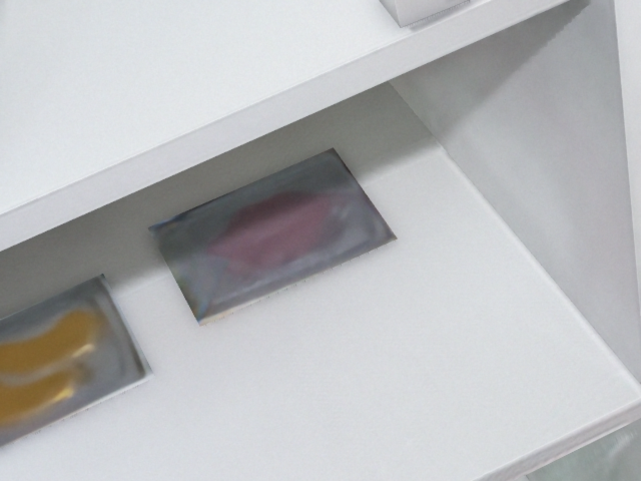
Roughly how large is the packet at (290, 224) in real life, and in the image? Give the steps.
Actual size ≈ 11.1 cm
Edge pixels: (173, 277), (364, 192)
Size in the image = √((364 − 173)² + (277 − 192)²) = 209 px
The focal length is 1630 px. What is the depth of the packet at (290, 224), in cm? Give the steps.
Distance from the camera = focal length × actual size / size in the image = 1630 × 11.1 / 209 = 86.6 cm
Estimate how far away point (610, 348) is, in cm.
76.4
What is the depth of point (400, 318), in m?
0.802
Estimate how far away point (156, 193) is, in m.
0.901
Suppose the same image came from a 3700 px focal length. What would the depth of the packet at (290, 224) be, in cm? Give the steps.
Distance from the camera = focal length × actual size / size in the image = 3700 × 11.1 / 209 = 196.5 cm
